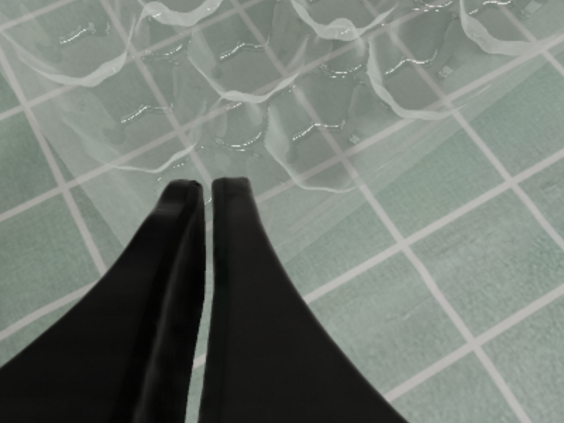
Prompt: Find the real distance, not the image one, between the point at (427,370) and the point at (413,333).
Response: 1.2 cm

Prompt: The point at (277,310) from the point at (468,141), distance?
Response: 16.5 cm

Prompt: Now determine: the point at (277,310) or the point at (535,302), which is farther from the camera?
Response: the point at (535,302)

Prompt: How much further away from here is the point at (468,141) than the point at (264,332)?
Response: 14.8 cm

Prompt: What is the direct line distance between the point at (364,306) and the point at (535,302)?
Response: 5.6 cm

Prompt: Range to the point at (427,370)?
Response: 18.7 cm

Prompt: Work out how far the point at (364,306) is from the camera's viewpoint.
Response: 19.3 cm

